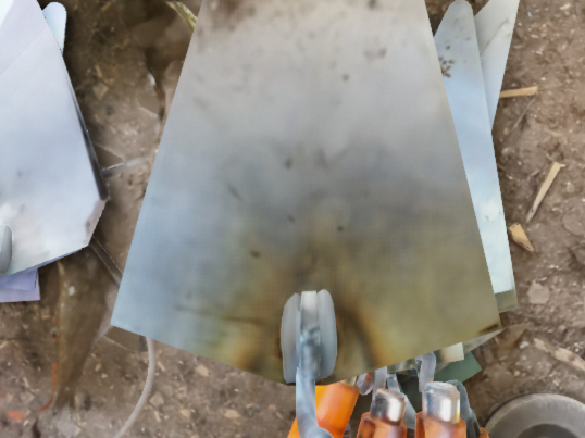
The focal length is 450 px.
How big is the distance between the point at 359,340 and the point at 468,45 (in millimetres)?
202

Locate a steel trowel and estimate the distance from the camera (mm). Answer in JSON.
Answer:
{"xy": [283, 236], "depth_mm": 148}

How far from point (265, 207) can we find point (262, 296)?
3.2 cm

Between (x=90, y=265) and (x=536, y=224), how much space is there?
0.329 meters

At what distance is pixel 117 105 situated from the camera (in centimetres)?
31.3

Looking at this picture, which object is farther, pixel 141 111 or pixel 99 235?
pixel 99 235

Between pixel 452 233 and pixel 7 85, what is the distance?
304 mm

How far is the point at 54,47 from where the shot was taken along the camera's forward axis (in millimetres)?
293

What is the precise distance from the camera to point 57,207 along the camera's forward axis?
312 mm

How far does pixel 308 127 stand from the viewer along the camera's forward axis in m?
0.137

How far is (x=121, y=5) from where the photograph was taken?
0.989 feet

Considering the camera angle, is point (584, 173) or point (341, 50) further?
point (584, 173)

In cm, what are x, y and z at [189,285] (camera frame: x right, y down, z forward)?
(-3.5, 2.3, 15.3)

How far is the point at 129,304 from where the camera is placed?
0.155 m

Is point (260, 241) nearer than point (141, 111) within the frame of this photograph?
Yes

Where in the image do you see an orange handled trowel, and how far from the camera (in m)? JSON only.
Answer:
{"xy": [490, 24], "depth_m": 0.273}

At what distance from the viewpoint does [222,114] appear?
0.444 ft

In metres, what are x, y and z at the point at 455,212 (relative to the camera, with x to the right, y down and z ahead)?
(0.053, -0.002, 0.146)

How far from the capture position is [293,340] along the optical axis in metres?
0.156
